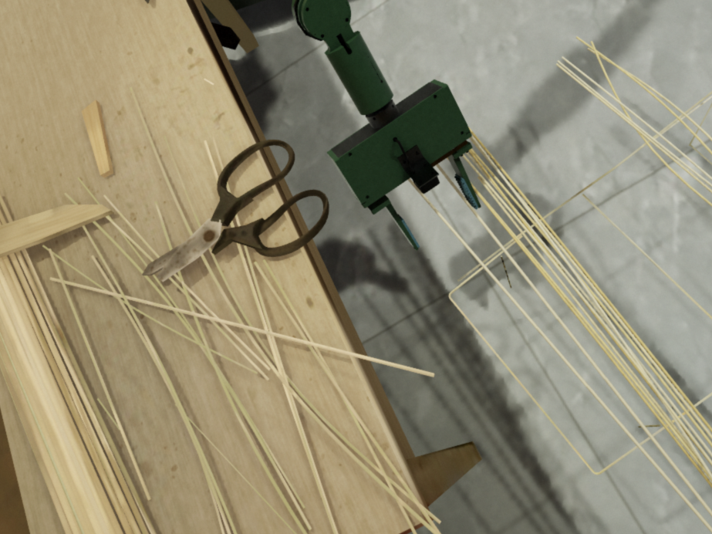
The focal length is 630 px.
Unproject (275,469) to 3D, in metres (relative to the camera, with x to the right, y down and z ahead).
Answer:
(-0.068, 0.171, 0.531)

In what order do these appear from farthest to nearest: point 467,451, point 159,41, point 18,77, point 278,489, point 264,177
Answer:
point 467,451
point 18,77
point 159,41
point 264,177
point 278,489

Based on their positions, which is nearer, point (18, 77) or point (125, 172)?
point (125, 172)

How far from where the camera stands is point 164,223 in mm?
625

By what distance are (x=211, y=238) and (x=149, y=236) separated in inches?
3.36

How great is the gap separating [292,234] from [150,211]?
0.160m

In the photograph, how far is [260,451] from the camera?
1.767ft

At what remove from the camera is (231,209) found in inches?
23.09

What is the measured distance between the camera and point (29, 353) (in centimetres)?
60.8

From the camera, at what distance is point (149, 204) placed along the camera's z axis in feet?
2.088

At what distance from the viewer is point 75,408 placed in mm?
583

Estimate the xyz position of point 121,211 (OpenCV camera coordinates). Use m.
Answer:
(-0.240, -0.056, 0.645)

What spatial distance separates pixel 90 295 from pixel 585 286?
1.766 ft

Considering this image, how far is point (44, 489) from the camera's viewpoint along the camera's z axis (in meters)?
0.592

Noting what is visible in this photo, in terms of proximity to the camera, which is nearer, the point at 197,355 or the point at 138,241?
the point at 197,355

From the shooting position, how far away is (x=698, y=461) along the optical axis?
0.652 metres

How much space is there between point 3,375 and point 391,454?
402 millimetres
